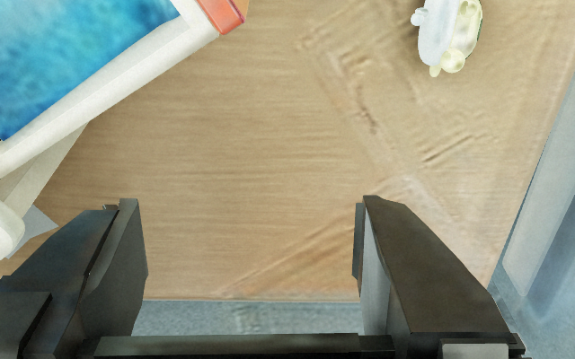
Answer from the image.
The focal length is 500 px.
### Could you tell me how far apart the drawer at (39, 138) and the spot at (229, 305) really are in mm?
209 mm

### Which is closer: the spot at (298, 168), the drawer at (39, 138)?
the drawer at (39, 138)

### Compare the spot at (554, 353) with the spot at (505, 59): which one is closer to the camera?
the spot at (505, 59)

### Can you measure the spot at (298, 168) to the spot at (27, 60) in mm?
139 mm

